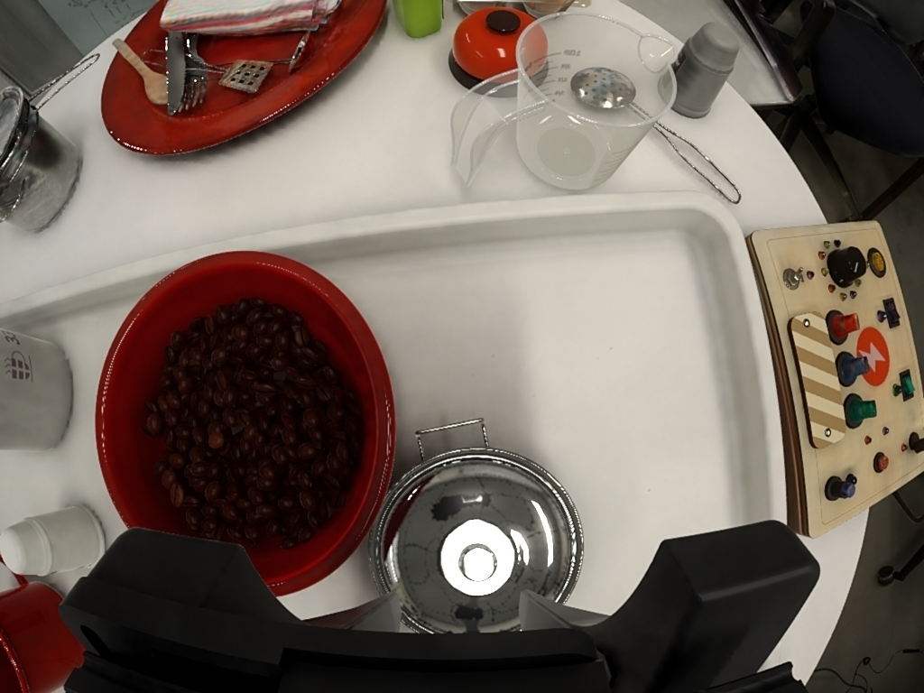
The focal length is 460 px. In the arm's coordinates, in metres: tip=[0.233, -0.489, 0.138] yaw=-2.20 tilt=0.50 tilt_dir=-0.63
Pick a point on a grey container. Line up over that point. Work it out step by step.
Grey container: pixel (704, 76)
Going straight down, the gripper lands at: (459, 566)
Offset right in the picture ~ 0.167 m
Offset up in the picture ~ 0.277 m
Picture right, in the arm's axes = (cos(yaw), sin(yaw)) = (cos(-2.20), sin(-2.20)) = (-0.589, -0.808)
Picture up, in the arm's axes = (-sin(yaw), cos(yaw)) = (0.808, -0.589)
Move = offset right * picture right + offset up * picture up = 0.167 * (-0.589, -0.808) + 0.277 * (0.808, -0.589) = (0.125, -0.298) m
New position = tip + move = (0.233, -0.489) + (0.125, -0.298) = (0.358, -0.787) m
Distance to move = sqrt(0.125**2 + (-0.298)**2) = 0.323 m
Lined up before the move (within 0.02 m)? 0.323 >= 0.02, so no
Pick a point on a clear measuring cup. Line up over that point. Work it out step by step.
Clear measuring cup: pixel (563, 119)
Going straight down, the gripper lands at: (459, 566)
Offset right in the picture ~ 0.050 m
Offset up in the picture ~ 0.197 m
Picture right, in the arm's axes = (cos(yaw), sin(yaw)) = (cos(-2.20), sin(-2.20)) = (-0.589, -0.808)
Picture up, in the arm's axes = (-sin(yaw), cos(yaw)) = (0.808, -0.589)
Move = offset right * picture right + offset up * picture up = 0.050 * (-0.589, -0.808) + 0.197 * (0.808, -0.589) = (0.130, -0.156) m
New position = tip + move = (0.233, -0.489) + (0.130, -0.156) = (0.363, -0.645) m
Distance to move = sqrt(0.130**2 + (-0.156)**2) = 0.203 m
Lined up before the move (within 0.02 m)? 0.203 >= 0.02, so no
